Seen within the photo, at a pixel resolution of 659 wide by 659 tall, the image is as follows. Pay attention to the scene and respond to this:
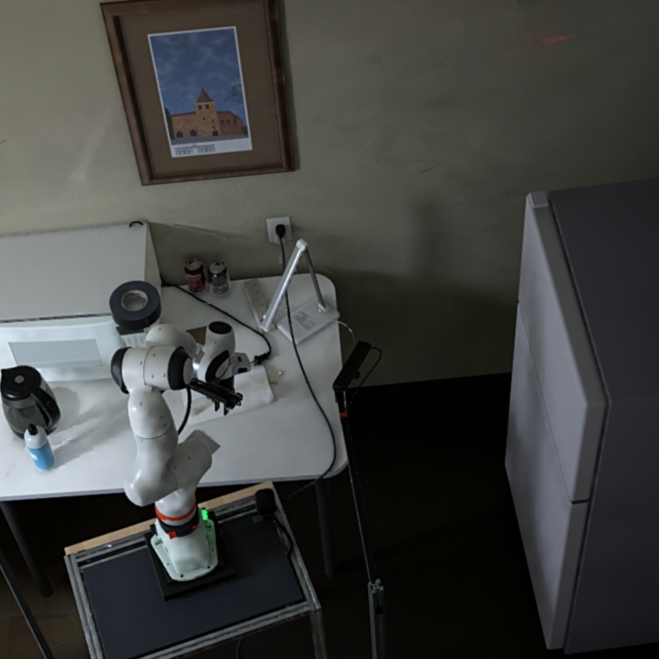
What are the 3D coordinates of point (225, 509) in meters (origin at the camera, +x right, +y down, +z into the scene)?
(-0.310, 0.539, 4.290)

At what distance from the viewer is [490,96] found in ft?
14.015

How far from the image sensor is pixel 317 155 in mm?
4411

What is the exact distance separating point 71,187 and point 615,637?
2.235 metres

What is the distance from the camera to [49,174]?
4384mm

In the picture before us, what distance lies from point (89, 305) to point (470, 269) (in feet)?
4.372

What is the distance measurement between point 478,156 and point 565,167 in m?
0.294

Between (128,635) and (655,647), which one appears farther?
(655,647)

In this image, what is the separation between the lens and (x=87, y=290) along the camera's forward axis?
14.507 feet

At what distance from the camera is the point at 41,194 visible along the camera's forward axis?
14.604 ft

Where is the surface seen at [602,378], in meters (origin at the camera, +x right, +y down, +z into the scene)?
(0.679, 0.123, 3.572)

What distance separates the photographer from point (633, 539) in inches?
161.21

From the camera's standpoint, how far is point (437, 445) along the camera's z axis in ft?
17.190

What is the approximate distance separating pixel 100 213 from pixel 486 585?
1798 mm

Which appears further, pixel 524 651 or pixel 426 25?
pixel 524 651

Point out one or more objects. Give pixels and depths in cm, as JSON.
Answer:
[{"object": "white power strip", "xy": [252, 291], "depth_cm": 474.1}, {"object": "black tape", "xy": [126, 319], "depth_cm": 428.1}, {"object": "desk lamp", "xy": [300, 334], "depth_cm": 463.9}, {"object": "blue white squeeze bottle", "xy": [35, 446], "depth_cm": 426.9}, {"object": "black glass kettle", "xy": [16, 387], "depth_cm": 431.3}]

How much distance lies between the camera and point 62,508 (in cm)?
516.0

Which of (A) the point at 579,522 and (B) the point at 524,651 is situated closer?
(A) the point at 579,522
